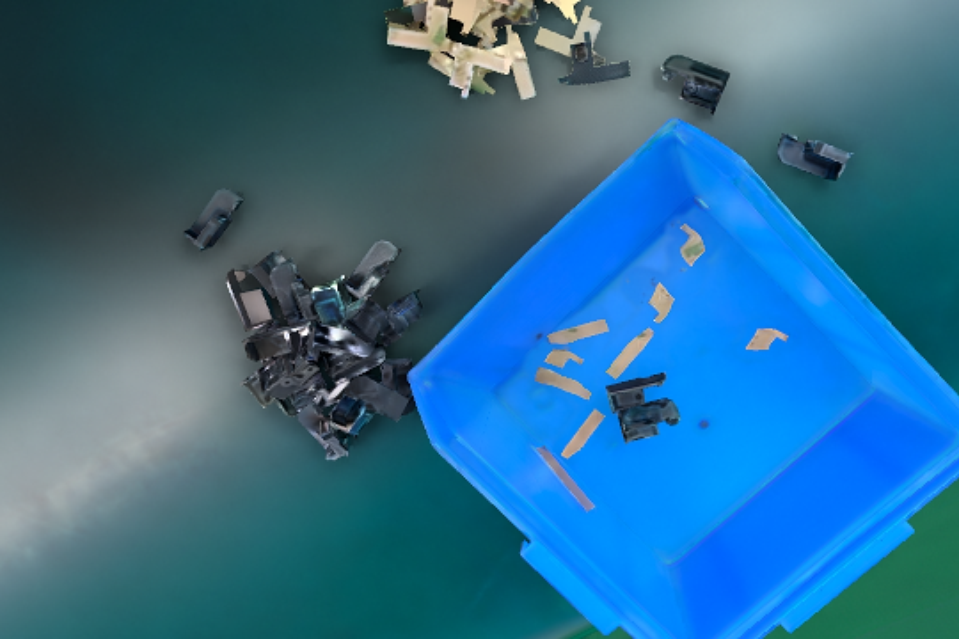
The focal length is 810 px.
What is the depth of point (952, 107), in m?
0.283
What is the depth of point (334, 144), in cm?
29.0
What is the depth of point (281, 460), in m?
0.315
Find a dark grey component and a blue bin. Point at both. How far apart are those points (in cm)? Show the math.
Dark grey component: at (812, 157), depth ~ 28.6 cm
Blue bin: at (739, 515), depth ~ 30.2 cm
Gap across the image ~ 13.2 cm
Depth gap = 30.2 - 28.6 = 1.6 cm
Distance = sqrt(gap across the image**2 + depth gap**2) = sqrt(13.2**2 + 1.6**2) = 13.3 cm
